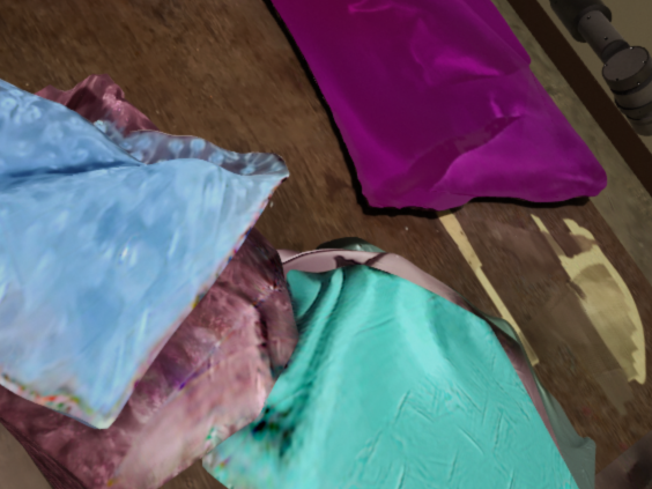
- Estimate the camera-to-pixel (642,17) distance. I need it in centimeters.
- 243.9 centimeters.
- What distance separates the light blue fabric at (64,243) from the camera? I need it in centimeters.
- 30.6 centimeters.
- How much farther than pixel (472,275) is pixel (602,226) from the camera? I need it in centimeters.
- 16.4 centimeters.
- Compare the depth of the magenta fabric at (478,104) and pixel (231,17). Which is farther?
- The magenta fabric at (478,104).
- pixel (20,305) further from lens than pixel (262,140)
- No.
